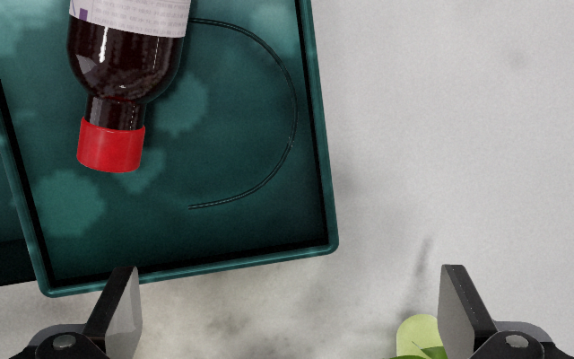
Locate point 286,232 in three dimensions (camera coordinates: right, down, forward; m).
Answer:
(0.000, 0.025, 0.317)

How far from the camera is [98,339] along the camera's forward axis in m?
0.156

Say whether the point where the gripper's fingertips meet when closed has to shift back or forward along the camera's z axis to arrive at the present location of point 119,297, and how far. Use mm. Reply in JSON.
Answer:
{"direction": "back", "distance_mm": 34}

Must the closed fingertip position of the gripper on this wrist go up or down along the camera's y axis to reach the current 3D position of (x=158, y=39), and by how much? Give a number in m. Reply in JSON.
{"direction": "up", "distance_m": 0.080}

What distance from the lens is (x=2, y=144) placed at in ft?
0.935

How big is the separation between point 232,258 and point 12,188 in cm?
10.2

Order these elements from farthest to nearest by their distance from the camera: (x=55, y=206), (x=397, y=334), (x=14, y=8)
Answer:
1. (x=397, y=334)
2. (x=55, y=206)
3. (x=14, y=8)

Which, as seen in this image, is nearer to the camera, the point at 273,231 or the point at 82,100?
the point at 82,100

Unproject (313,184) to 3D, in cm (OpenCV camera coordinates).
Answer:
(1.2, 0.2, 31.1)

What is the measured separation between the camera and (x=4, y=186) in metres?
0.365

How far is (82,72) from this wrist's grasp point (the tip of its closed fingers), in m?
0.111

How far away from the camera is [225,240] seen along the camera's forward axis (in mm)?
316

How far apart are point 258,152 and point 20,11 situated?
11.5cm

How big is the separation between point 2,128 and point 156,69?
81mm

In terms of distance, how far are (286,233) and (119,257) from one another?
78 millimetres

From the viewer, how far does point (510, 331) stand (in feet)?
0.499

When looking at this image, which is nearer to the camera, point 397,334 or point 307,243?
point 307,243

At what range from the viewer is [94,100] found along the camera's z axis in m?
0.260

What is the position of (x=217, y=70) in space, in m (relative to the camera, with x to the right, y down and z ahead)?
(-0.030, -0.047, 0.290)

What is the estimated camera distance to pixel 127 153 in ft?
0.878

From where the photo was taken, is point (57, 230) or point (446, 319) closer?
point (446, 319)

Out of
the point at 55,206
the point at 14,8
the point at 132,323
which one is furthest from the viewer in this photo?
the point at 55,206

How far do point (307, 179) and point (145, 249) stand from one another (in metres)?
0.082

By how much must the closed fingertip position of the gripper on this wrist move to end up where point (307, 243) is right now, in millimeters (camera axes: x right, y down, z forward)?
(9, 1, 111)

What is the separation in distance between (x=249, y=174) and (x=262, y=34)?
2.47 inches

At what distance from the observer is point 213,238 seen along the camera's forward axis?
1.033 feet

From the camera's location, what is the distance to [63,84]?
11.29 inches
